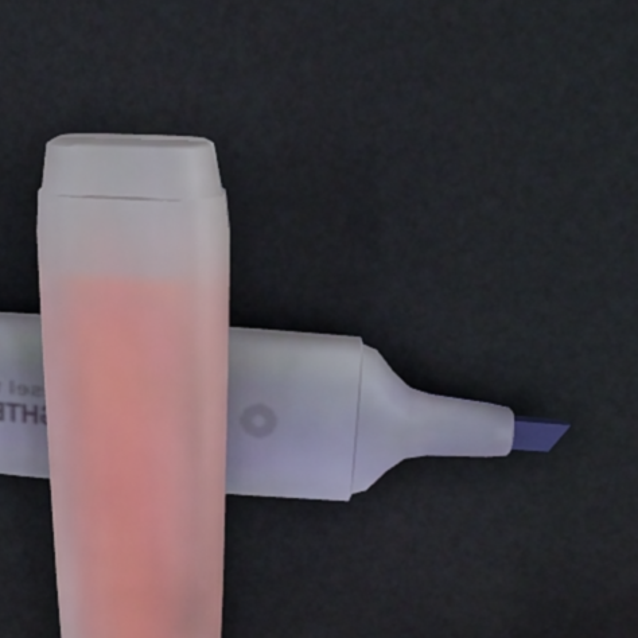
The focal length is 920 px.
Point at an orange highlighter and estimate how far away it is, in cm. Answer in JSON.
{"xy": [125, 290], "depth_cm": 11.3}
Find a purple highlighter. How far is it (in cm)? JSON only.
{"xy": [298, 436], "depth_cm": 13.1}
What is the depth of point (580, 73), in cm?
13.0
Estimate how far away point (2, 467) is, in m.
0.140
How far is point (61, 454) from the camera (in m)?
0.123
